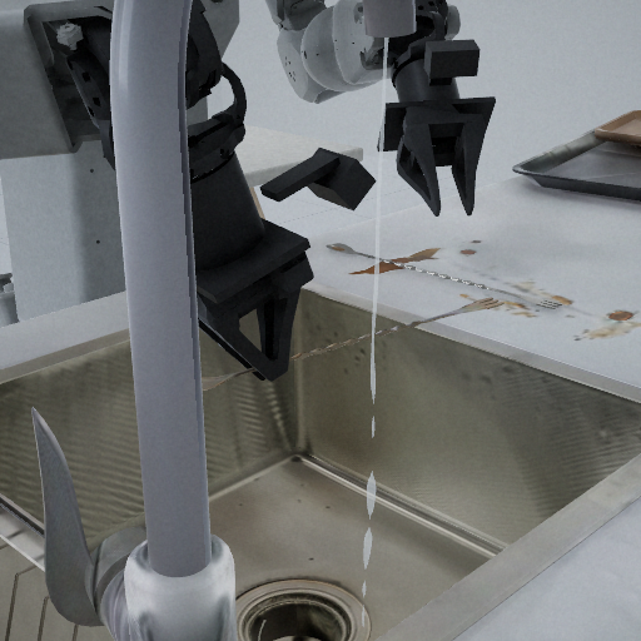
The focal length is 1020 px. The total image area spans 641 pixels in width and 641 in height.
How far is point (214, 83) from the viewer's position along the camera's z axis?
557mm

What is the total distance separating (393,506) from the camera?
0.892m

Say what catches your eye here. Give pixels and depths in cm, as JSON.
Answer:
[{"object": "grey gooseneck faucet", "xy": [140, 597], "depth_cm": 36.1}, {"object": "twisted spoon fork utensil", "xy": [490, 302], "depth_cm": 75.1}]

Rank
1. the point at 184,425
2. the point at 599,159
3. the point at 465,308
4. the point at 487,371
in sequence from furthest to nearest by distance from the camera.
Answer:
the point at 599,159 → the point at 487,371 → the point at 465,308 → the point at 184,425

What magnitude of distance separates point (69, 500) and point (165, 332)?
121 millimetres

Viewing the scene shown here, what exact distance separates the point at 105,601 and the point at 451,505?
1.625 ft

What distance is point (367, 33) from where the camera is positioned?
450mm

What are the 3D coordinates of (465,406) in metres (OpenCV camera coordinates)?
(0.117, 0.069, 0.821)

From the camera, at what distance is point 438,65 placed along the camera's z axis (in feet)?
2.841

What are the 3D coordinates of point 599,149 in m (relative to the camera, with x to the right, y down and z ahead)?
(0.401, -0.246, 1.467)

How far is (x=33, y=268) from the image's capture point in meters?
1.139

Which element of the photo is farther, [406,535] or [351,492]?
[351,492]

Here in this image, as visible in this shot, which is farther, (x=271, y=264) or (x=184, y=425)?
(x=271, y=264)

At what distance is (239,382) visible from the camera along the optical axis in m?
0.913

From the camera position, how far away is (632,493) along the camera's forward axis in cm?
59.2

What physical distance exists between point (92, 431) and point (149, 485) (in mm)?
471

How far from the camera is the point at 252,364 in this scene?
25.21 inches

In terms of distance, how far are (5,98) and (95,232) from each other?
0.535 meters
